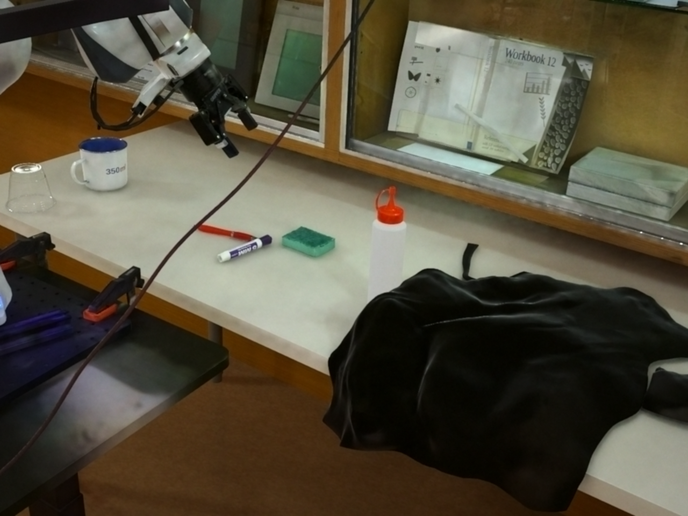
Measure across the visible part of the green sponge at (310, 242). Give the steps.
Real size ≈ 8.9 cm
Edges: (286, 233), (330, 250)
Size in pixels = √((330 − 286)² + (250 − 233)²) = 47 px
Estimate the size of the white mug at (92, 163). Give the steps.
Real size ≈ 10.9 cm
Edges: (72, 163), (126, 163)
Size in pixels = 126 − 72 = 54 px
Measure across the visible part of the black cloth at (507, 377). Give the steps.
Real size ≈ 40.8 cm
Edges: (347, 332), (635, 413)
Size in pixels = √((635 − 347)² + (413 − 332)²) = 299 px
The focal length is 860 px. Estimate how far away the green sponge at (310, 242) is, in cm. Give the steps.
Distance from the camera = focal length × real size ÷ size in pixels = 860 × 8.9 ÷ 47 = 162.9 cm
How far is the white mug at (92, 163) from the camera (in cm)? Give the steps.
Distance from the camera = focal length × real size ÷ size in pixels = 860 × 10.9 ÷ 54 = 173.6 cm
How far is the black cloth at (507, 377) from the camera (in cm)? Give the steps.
Distance from the camera = focal length × real size ÷ size in pixels = 860 × 40.8 ÷ 299 = 117.4 cm
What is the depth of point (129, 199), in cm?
174.6
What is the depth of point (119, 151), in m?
1.75
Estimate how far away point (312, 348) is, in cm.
128.2
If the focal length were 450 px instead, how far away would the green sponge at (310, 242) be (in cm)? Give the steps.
Distance from the camera = focal length × real size ÷ size in pixels = 450 × 8.9 ÷ 47 = 85.2 cm
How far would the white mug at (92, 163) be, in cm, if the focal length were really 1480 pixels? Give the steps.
Distance from the camera = focal length × real size ÷ size in pixels = 1480 × 10.9 ÷ 54 = 298.7 cm
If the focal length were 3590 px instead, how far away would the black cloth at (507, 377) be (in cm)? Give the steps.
Distance from the camera = focal length × real size ÷ size in pixels = 3590 × 40.8 ÷ 299 = 489.9 cm
